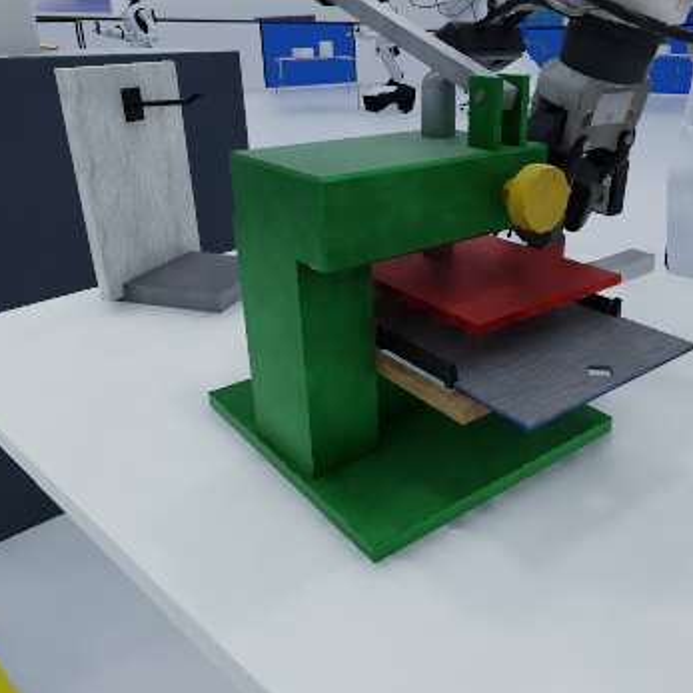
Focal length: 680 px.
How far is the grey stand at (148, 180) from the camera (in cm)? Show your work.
True span ≈ 22.9 cm
Edge pixels: (125, 64), (174, 307)
Span in pixels = √((174 − 125)² + (307 − 64)²) = 248 px
Depth = focal length × true span / span in pixels = 680 × 22.9 / 248 = 62.8 cm
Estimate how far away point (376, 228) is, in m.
0.322
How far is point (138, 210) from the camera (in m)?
0.665
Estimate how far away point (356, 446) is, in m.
0.394
